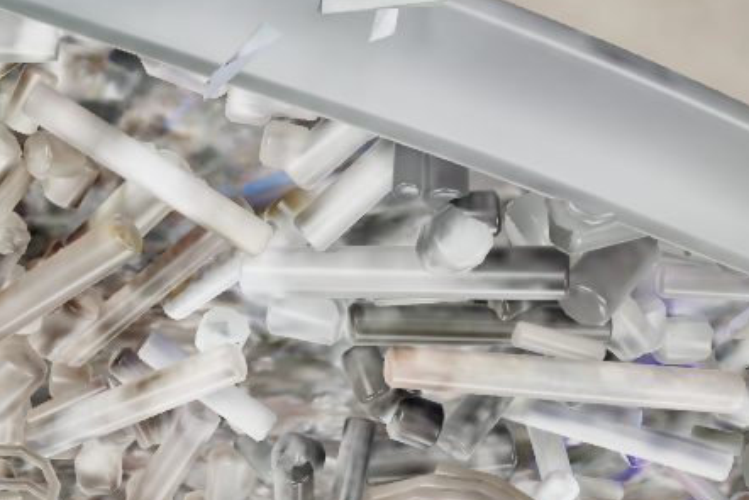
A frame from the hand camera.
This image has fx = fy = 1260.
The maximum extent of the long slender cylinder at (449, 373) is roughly four centimetres.
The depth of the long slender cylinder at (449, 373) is twelve centimetres.
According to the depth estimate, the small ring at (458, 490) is thirteen centimetres from the camera.
